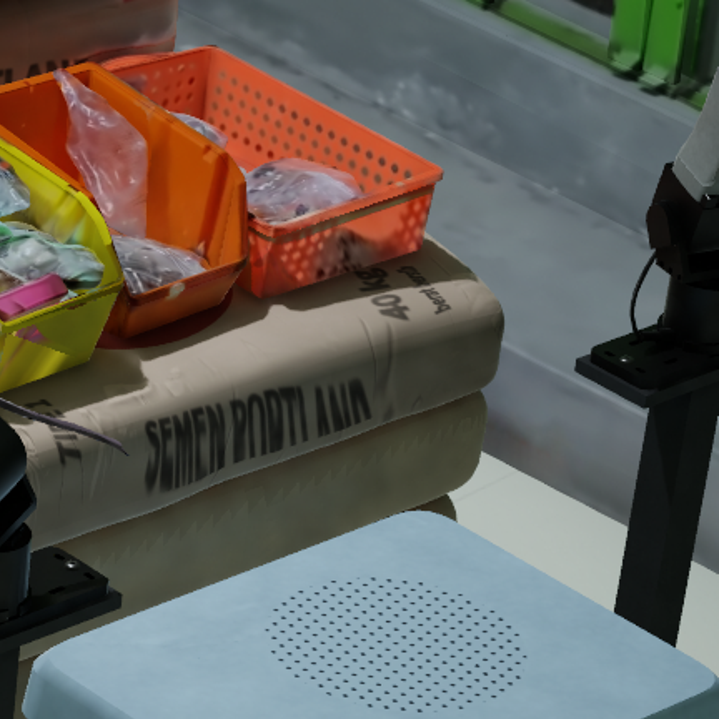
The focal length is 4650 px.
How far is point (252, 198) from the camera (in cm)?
397.2
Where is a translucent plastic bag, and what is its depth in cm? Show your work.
Position in the image: (120, 153)
Opposite edges: (63, 68), (146, 218)
Size in pixels = sqrt((146 - 63)^2 + (218 - 68)^2) = 171 px
True size: about 14.7 cm
Distance from the camera = focal length * true size / size in pixels = 4650 * 14.7 / 171 = 399.7 cm
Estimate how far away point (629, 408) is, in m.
4.662
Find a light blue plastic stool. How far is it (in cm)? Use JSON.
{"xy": [440, 644], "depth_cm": 373.8}
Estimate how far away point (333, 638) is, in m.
3.737
